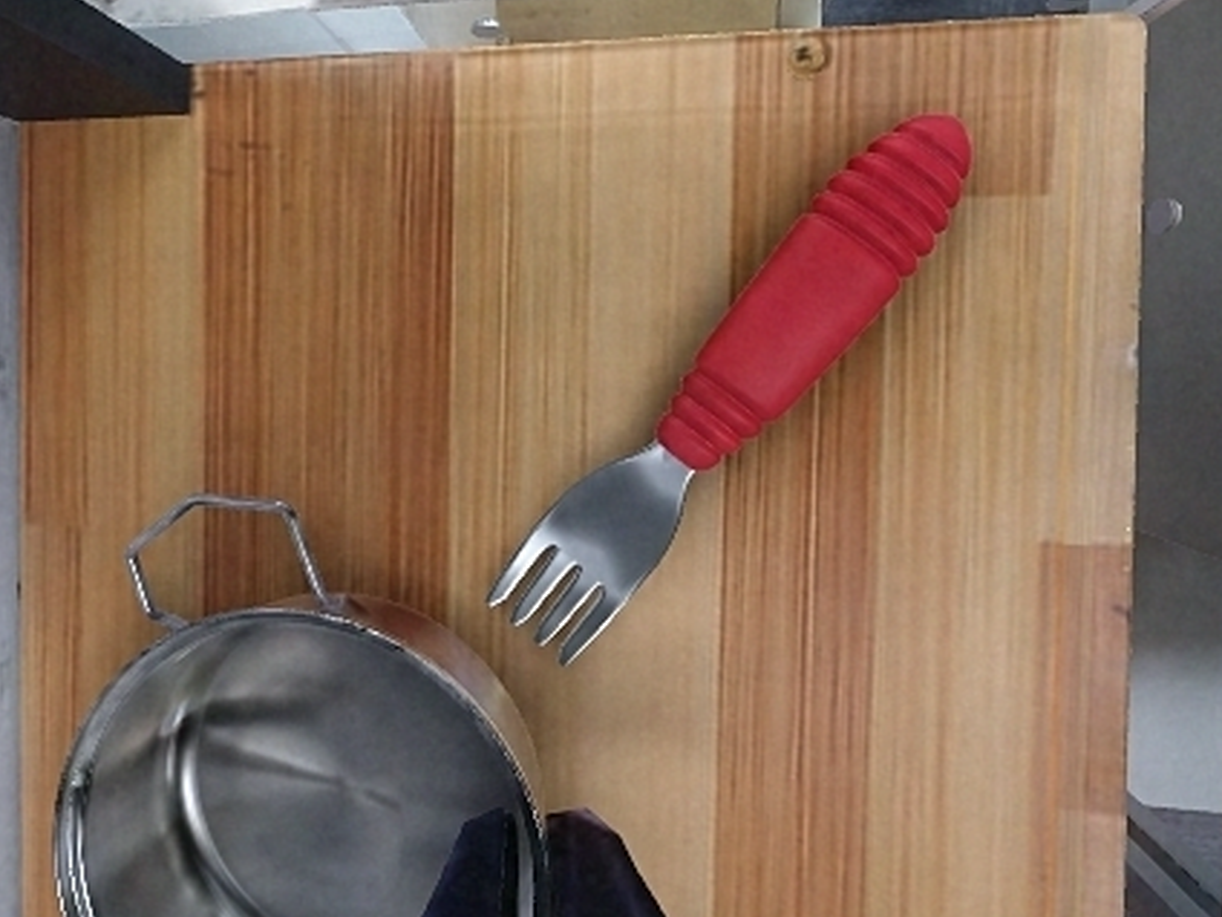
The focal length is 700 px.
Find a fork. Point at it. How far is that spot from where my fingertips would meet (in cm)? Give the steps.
Where the fingertips would meet: pixel (532, 848), depth ~ 14.1 cm
Fork: pixel (843, 260), depth ~ 13.1 cm
Forward = object depth - fingertip depth = 13.1 - 14.1 = -1.0 cm
Right of the fingertips ~ 5.8 cm
Down from the fingertips ~ -11.7 cm
Straight-line distance = sqrt(forward**2 + right**2 + down**2) = sqrt((-1.0)**2 + 5.8**2 + (-11.7)**2) = 13.1 cm
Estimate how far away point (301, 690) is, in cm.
16.6
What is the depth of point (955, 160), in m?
0.132
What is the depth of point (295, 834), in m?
0.166
